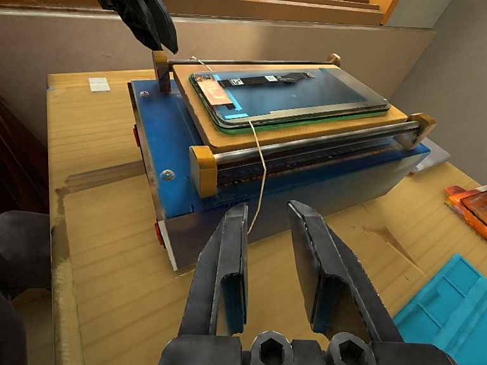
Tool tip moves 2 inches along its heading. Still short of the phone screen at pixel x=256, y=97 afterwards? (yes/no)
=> yes
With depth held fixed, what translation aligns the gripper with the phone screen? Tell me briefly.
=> Just 0.2 inches left and 1.6 inches up.
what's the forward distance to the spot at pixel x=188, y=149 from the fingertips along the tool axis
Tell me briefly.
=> I'd say 2.2 inches.
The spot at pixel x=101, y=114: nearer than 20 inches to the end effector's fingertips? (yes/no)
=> yes
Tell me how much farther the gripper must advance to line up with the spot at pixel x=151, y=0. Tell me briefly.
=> The spot at pixel x=151, y=0 is 6.9 inches ahead.
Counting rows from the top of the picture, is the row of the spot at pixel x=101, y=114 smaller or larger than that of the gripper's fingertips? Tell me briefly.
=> The row number is smaller for the spot at pixel x=101, y=114.
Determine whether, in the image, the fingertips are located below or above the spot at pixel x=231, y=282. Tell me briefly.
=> The fingertips appear above the spot at pixel x=231, y=282 in the image.
